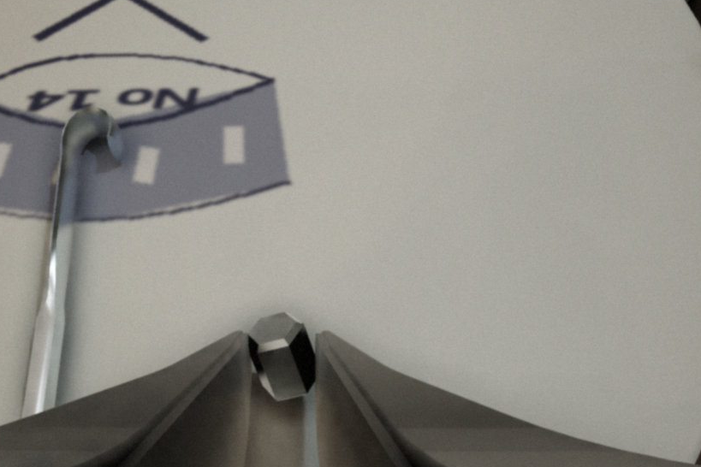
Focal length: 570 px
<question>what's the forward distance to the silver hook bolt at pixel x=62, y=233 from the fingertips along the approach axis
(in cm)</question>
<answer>2.7 cm</answer>
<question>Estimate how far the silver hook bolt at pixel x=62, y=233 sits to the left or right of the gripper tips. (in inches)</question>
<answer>left: 1.8 in</answer>
